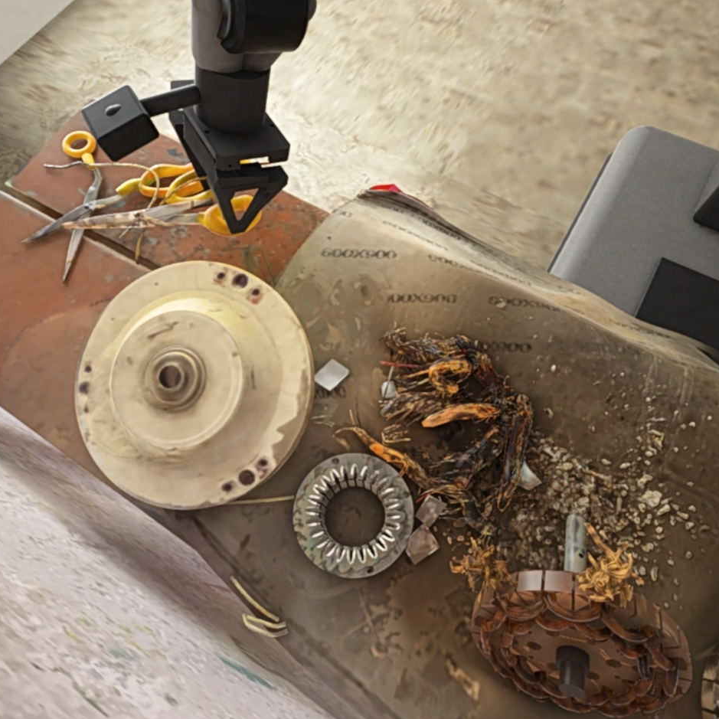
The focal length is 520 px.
| the surface at (633,227) depth from viewpoint | 0.858 m |
| the yellow handled scissors at pixel (188,204) or the cream fan motor casing at pixel (155,419) farther away | the yellow handled scissors |
| the slotted stator ring at pixel (392,550) camera distance | 0.385 m |
| the surface at (503,256) camera depth | 0.600 m |
| depth reading for the surface at (710,337) | 0.770 m |
| the surface at (642,416) camera distance | 0.440 m |
| the surface at (150,312) depth | 0.430 m |
